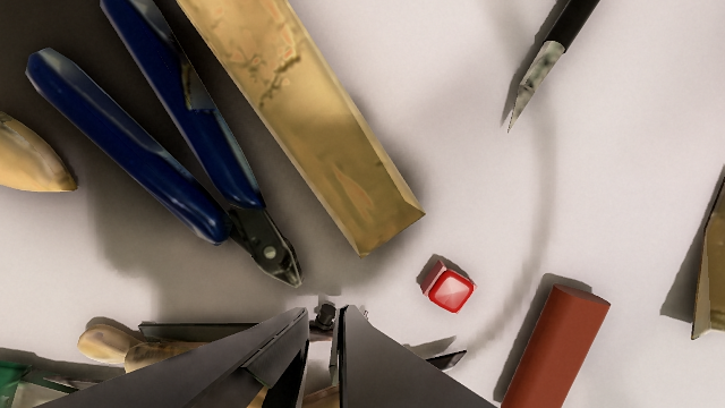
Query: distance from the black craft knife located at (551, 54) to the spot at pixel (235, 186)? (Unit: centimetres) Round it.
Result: About 12 cm.
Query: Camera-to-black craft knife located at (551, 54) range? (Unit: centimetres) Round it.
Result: About 10 cm.
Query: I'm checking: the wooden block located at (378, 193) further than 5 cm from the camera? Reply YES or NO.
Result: YES.
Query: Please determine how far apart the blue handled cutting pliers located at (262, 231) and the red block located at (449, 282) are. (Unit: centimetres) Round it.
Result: About 8 cm.
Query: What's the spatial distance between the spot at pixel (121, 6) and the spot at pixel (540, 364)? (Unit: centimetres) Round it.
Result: About 20 cm.
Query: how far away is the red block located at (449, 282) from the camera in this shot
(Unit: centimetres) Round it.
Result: About 12 cm.
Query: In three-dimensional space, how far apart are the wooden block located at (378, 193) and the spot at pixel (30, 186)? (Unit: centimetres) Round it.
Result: About 13 cm.
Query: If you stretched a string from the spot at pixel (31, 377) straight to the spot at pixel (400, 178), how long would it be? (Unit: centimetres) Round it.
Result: About 17 cm.
